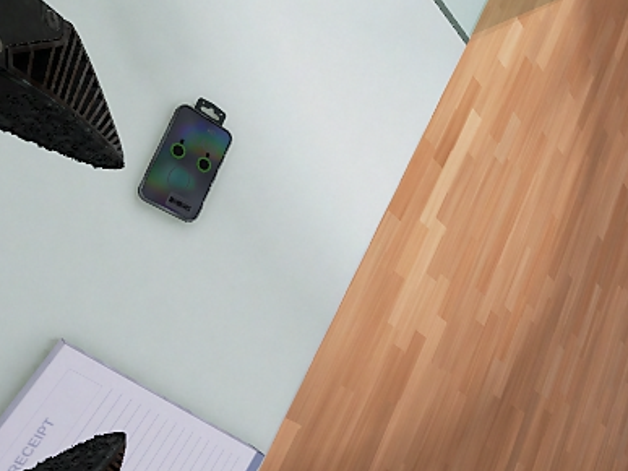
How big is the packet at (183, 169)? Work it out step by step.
True size ≈ 10.8 cm
Opposite edges: (163, 211), (214, 105)
Apparent size = √((214 - 163)² + (211 - 105)²) = 118 px
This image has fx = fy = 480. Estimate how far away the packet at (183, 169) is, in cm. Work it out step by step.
Depth = focal length · true size / apparent size = 480 · 10.8 / 118 = 43.9 cm
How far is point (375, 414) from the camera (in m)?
1.608
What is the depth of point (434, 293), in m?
1.748
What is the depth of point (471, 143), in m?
1.837
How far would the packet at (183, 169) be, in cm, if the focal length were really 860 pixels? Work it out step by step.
Depth = focal length · true size / apparent size = 860 · 10.8 / 118 = 78.7 cm
